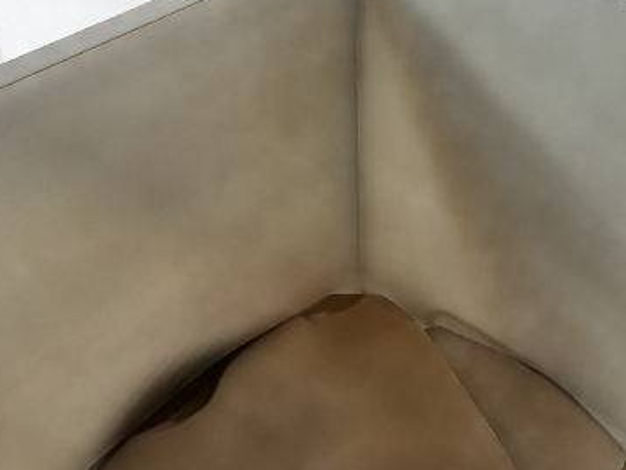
> Point (468,148): less than 20 in from camera? Return a boolean.
true
> Point (223,148): less than 7 in from camera? Return a boolean.
false
> Point (459,84): less than 10 in from camera? Return a boolean.
false
